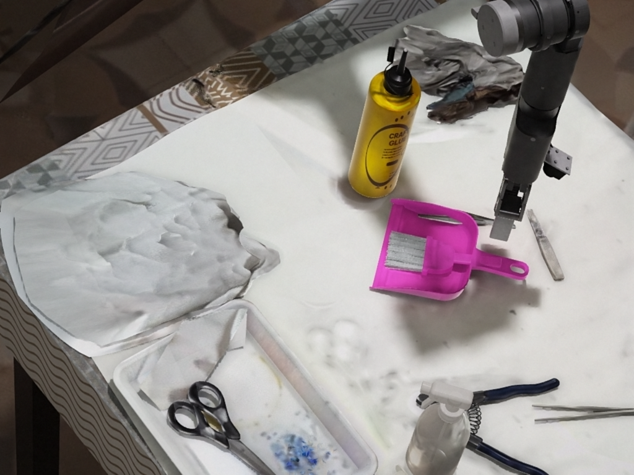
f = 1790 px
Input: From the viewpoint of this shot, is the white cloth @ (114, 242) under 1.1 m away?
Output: no
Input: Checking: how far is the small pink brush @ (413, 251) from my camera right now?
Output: 2.15 m
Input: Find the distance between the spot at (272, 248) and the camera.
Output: 2.13 m
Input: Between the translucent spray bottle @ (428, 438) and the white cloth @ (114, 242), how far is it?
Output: 0.44 m
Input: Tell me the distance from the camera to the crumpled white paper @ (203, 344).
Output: 2.02 m
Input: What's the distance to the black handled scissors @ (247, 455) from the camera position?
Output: 1.97 m
